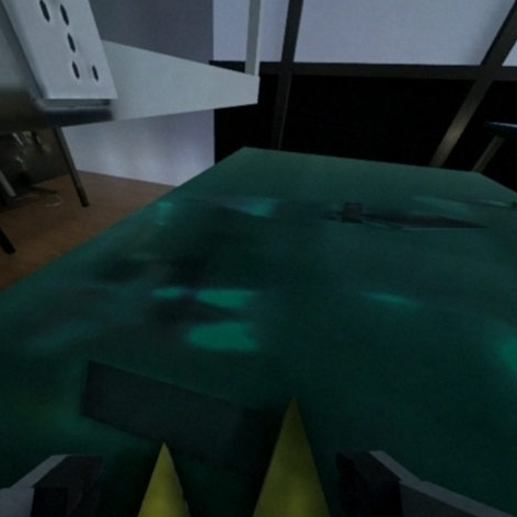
From the end effector fingertips to the spot at [429, 341] it is 15.3 cm.
Right now, the spot at [351, 318] is 12.7 cm from the gripper tips.
